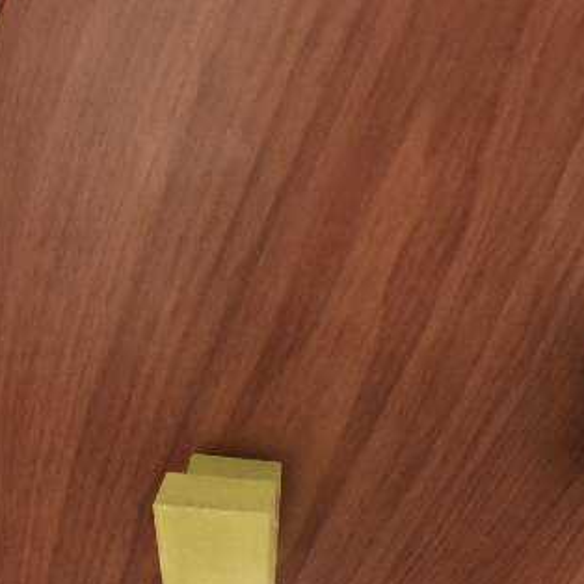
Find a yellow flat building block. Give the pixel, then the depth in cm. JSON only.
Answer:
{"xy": [209, 551], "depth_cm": 13.4}

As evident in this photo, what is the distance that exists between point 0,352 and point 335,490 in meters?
0.117

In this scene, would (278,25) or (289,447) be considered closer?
(278,25)

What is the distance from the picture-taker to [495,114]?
0.464 ft

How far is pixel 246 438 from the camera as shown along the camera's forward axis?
6.90 inches

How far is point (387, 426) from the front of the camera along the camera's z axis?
0.173 m

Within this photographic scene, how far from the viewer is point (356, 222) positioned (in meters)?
0.152

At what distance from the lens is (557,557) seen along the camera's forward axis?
19.5 cm

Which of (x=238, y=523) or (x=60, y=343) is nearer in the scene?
(x=238, y=523)

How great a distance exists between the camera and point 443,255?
0.155m

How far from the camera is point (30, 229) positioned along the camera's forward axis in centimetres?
15.4

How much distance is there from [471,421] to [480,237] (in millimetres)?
60

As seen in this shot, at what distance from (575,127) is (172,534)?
15.3 centimetres

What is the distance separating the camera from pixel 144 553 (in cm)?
19.4

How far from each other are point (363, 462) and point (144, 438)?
7.0 centimetres

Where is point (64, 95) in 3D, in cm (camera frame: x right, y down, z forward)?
(-6.3, -5.2, 14.2)

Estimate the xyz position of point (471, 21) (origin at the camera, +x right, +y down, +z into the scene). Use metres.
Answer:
(0.047, -0.071, 0.133)
